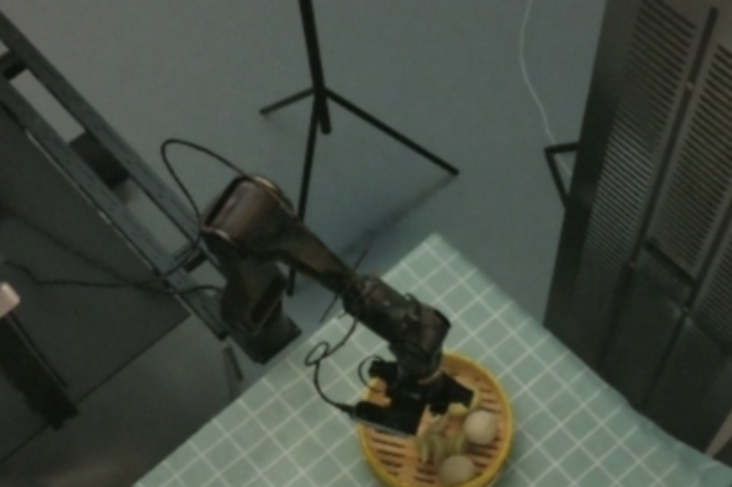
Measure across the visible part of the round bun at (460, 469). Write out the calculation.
Real span ~ 5.1 cm
Opposite edges: (439, 477), (473, 465)
Span in the image = sqrt((473 - 439)**2 + (477 - 465)**2) = 36 px
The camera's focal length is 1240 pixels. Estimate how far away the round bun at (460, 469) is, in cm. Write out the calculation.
Depth = focal length * real span / span in the image = 1240 * 5.1 / 36 = 175.7 cm
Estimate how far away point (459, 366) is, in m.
1.819
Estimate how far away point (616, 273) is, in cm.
199.2
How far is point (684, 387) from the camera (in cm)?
211.4
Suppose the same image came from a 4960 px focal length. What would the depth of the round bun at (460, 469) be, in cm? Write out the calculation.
Depth = focal length * real span / span in the image = 4960 * 5.1 / 36 = 702.7 cm
